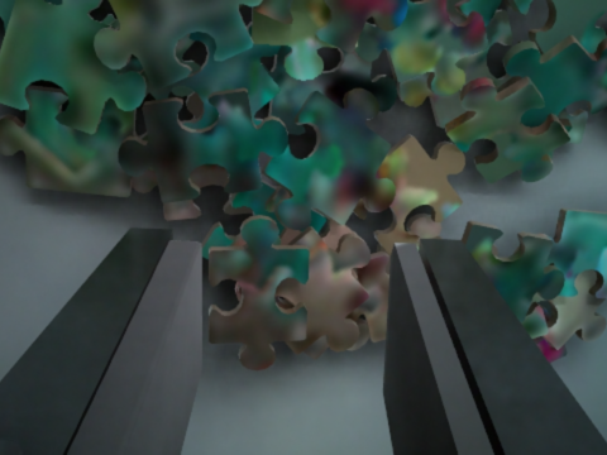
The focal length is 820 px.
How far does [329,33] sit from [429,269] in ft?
0.128

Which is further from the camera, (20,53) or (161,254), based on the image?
(20,53)

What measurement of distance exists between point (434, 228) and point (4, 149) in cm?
6.1

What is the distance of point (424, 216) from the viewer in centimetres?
12.0

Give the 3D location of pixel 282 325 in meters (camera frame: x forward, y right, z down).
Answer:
(0.111, -0.003, 0.013)

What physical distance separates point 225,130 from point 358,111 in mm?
19

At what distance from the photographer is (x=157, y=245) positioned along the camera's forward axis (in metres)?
0.075

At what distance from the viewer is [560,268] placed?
122 mm

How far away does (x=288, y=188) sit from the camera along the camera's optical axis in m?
0.108

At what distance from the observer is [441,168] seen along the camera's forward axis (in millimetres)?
116

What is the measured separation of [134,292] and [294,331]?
0.162 feet

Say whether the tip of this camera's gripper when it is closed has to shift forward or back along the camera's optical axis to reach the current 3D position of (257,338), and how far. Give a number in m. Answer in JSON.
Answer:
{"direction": "forward", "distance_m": 0.030}

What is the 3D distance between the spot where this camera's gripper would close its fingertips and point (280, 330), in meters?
0.031

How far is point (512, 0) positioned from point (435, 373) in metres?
0.067

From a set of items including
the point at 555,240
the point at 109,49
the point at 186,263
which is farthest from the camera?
the point at 555,240

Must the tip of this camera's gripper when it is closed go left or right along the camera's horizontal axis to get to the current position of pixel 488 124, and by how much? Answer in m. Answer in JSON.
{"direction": "right", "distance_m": 0.027}

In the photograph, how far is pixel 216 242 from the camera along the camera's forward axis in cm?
11.3

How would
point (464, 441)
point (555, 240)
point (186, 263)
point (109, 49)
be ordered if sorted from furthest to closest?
point (555, 240) > point (109, 49) > point (186, 263) > point (464, 441)

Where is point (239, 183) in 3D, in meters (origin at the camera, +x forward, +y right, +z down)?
(0.107, -0.008, -0.006)

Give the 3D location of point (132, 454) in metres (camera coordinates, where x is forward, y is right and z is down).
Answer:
(0.047, -0.010, 0.013)

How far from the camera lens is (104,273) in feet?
0.223

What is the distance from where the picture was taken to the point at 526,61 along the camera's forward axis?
0.352 ft

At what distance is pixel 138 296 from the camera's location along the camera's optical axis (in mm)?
64

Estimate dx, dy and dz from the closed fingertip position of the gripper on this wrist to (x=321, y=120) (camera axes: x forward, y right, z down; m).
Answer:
(0.028, 0.003, -0.022)

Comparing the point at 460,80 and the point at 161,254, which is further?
the point at 460,80
